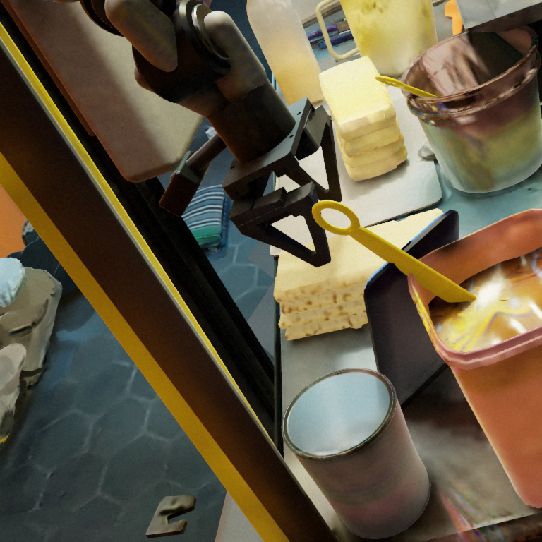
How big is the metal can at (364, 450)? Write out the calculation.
True size ≈ 11.5 cm
Edges: (314, 379), (415, 521)
Apparent size = √((415 - 314)² + (521 - 379)²) = 174 px
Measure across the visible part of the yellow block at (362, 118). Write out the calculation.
True size ≈ 6.7 cm
Edges: (335, 127), (394, 108)
Apparent size = √((394 - 335)² + (127 - 108)²) = 62 px
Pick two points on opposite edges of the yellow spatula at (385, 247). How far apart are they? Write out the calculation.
True size ≈ 11.1 cm
Edges: (314, 205), (474, 300)
Apparent size = √((474 - 314)² + (300 - 205)²) = 186 px
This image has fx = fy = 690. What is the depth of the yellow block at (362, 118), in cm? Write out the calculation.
Distance from the camera = focal length · true size / apparent size = 690 · 6.7 / 62 = 74.6 cm
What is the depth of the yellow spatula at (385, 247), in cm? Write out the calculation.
Distance from the camera = focal length · true size / apparent size = 690 · 11.1 / 186 = 41.2 cm
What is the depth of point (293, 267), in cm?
63.5
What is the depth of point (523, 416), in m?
0.367
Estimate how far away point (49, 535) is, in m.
1.827
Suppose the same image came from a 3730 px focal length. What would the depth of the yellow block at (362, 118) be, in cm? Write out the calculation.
Distance from the camera = focal length · true size / apparent size = 3730 · 6.7 / 62 = 403.1 cm
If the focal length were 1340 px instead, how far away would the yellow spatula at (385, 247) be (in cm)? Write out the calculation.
Distance from the camera = focal length · true size / apparent size = 1340 · 11.1 / 186 = 80.0 cm
